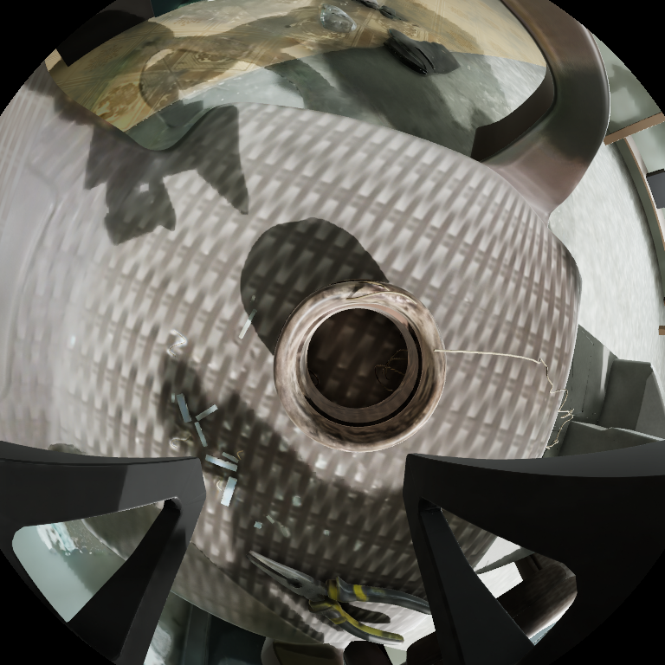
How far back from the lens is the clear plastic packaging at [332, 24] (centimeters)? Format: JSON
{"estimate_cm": 45.8}
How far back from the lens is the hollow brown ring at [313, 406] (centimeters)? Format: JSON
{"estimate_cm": 16.0}
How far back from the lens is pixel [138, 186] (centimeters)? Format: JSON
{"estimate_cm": 16.8}
